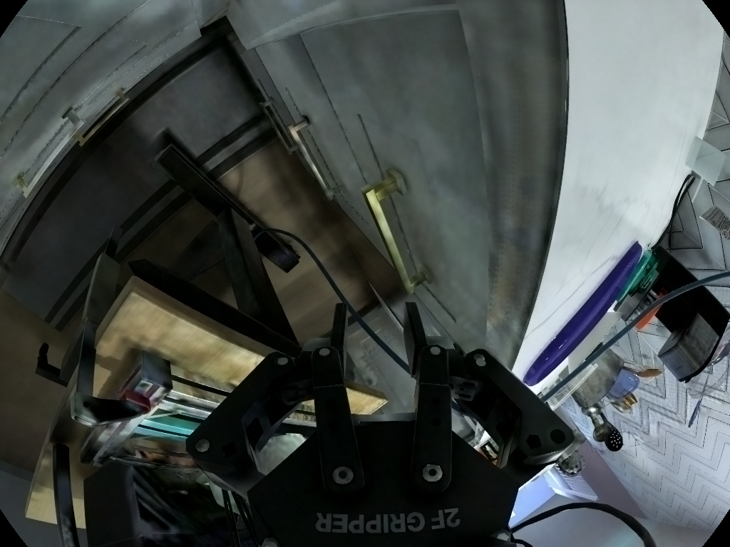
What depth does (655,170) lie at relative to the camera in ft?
0.38

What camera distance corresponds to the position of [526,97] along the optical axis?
5.5 centimetres

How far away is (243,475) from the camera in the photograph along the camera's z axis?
0.08 m

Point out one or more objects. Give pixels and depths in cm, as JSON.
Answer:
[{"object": "purple plastic lid", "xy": [620, 273], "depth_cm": 17.3}, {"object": "dark blue cable", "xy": [596, 354], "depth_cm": 29.7}]

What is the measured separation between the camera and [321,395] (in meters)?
0.10

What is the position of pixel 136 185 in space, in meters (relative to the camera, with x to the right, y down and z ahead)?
(-0.700, -0.270, 0.703)

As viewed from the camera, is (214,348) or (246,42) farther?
(246,42)

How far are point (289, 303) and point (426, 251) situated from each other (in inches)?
44.84

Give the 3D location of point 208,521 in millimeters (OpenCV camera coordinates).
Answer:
(-260, 413, 327)

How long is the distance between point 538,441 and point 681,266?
681 millimetres

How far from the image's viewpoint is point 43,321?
0.71 m

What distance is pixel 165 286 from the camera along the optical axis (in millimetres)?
285

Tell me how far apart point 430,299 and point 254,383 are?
0.31 metres

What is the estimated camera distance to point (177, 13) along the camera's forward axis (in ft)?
0.64

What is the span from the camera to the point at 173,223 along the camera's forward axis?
0.85 m

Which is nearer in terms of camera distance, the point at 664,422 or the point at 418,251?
the point at 418,251

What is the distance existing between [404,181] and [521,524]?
299 millimetres

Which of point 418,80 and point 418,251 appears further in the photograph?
point 418,251
